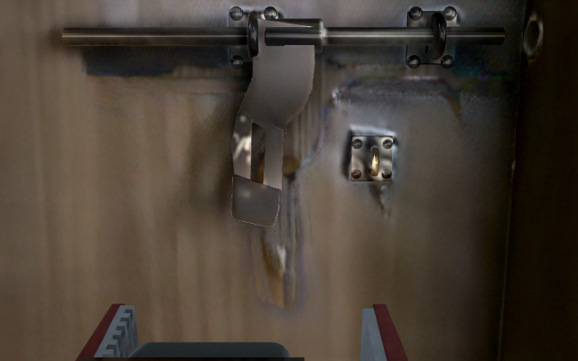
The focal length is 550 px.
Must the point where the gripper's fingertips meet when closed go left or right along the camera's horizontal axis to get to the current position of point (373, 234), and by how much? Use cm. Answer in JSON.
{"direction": "right", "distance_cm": 5.5}

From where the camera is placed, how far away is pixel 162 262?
28.5 cm

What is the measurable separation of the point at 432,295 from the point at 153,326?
5.78 inches

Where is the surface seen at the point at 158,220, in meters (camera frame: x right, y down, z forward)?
(-0.066, 0.020, 0.282)

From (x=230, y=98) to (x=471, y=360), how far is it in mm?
187

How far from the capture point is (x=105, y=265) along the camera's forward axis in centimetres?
28.6

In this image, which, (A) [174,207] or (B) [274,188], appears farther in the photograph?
(A) [174,207]

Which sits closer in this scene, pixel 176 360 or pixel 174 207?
pixel 176 360

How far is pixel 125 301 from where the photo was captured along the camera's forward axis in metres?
0.289

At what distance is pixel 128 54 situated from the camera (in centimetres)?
26.7

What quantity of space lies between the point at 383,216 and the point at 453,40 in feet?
0.299

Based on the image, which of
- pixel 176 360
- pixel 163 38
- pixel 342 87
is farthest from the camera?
pixel 342 87

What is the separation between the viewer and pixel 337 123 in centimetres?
27.3

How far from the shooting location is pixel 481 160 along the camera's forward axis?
10.87 inches

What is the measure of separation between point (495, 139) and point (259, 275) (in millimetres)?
137

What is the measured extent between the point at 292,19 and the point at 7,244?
18.3 cm

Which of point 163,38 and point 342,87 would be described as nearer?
point 163,38

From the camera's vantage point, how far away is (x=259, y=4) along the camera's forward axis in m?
0.263

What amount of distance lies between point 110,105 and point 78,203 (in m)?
0.053

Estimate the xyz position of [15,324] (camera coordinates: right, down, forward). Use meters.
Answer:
(-0.144, 0.076, 0.292)

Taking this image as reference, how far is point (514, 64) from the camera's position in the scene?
268 millimetres

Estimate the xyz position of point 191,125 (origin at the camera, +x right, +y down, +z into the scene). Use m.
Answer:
(-0.048, -0.027, 0.273)

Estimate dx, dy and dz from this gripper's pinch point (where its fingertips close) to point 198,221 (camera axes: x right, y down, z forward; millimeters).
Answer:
(-35, -24, 119)

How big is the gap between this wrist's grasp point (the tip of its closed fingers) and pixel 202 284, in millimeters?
129

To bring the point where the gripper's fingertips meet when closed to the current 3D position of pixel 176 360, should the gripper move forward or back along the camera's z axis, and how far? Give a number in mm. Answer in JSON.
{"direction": "back", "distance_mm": 96}

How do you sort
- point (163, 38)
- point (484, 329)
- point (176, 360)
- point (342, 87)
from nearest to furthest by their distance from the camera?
point (176, 360) < point (163, 38) < point (342, 87) < point (484, 329)

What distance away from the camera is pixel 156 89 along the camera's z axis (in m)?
0.270
